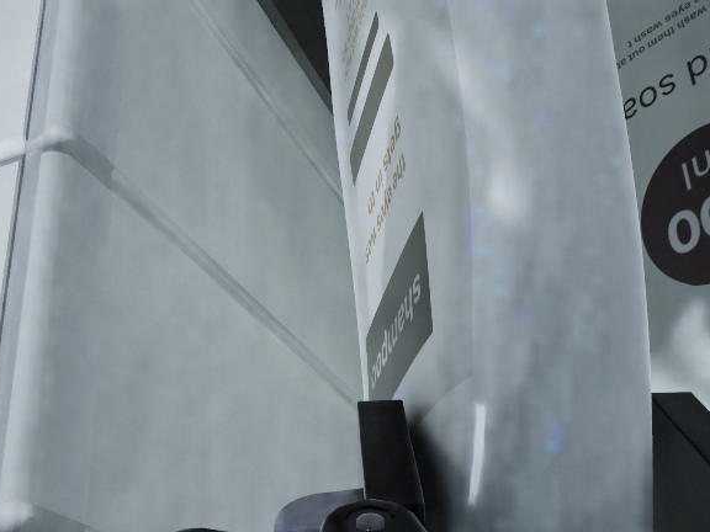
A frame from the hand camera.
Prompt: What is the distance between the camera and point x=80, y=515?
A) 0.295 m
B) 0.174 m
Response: B

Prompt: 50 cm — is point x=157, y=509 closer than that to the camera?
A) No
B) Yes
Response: B

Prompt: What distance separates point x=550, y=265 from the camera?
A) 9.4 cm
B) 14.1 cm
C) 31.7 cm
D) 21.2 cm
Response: B

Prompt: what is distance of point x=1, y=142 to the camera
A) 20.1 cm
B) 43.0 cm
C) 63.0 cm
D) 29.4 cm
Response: A

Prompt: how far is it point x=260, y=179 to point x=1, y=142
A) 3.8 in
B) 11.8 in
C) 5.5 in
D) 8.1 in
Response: A

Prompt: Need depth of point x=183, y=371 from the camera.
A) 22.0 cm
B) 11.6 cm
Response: A

